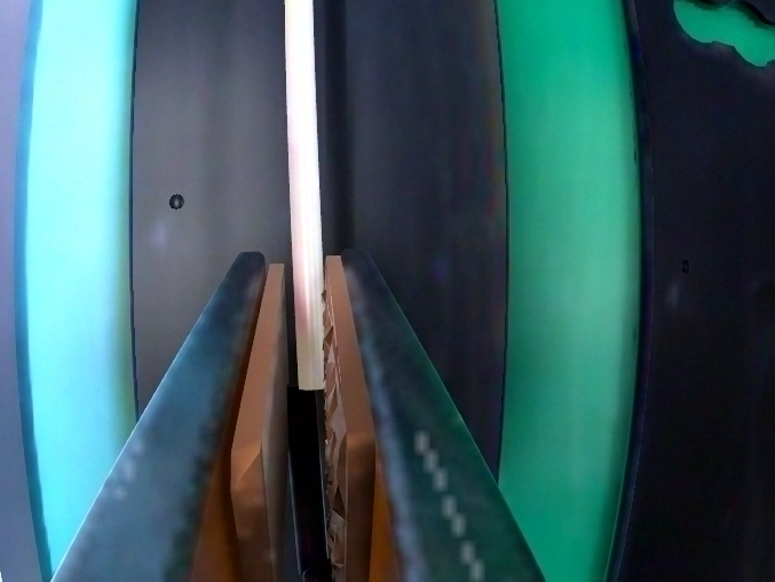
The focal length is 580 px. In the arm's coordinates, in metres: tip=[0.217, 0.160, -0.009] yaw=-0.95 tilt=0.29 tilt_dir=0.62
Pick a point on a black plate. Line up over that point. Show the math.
Black plate: pixel (738, 242)
Where the gripper would land: (306, 324)
Gap right in the picture ≈ 0.098 m
Gap up in the picture ≈ 0.017 m
Picture right, in the arm's axes = (cos(yaw), sin(yaw)) = (cos(-0.95), sin(-0.95)) = (0.582, -0.813)
Picture up, in the arm's axes = (-sin(yaw), cos(yaw)) = (0.813, 0.582)
Move = gap right × picture right + gap up × picture up = 0.098 × (0.582, -0.813) + 0.017 × (0.813, 0.582) = (0.071, -0.070) m
Target = tip + move = (0.217, 0.160) + (0.071, -0.070) = (0.288, 0.090) m
Distance to move = √(0.071² + (-0.070)²) = 0.100 m
Lined up to begin with (within 0.02 m)? 0.100 ≥ 0.02, so no
